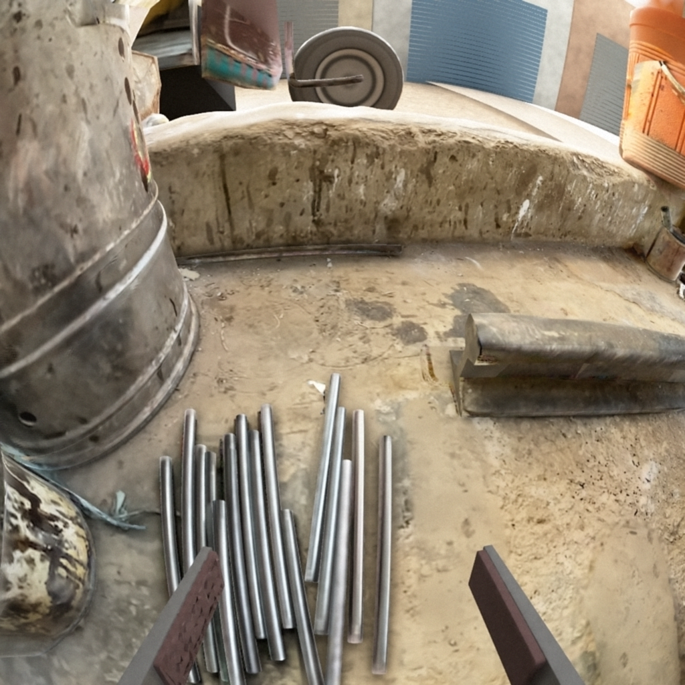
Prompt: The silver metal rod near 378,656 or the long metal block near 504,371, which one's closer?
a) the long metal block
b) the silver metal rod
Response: b)

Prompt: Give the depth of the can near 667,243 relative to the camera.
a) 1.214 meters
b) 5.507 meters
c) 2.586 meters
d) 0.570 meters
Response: d)

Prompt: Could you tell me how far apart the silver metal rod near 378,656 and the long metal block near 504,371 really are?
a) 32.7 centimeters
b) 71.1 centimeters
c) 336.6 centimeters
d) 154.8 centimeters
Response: a)

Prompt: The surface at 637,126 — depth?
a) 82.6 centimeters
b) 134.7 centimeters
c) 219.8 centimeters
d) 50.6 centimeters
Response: d)

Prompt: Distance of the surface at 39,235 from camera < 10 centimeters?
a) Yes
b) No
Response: b)

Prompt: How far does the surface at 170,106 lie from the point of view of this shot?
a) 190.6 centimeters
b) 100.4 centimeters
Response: b)

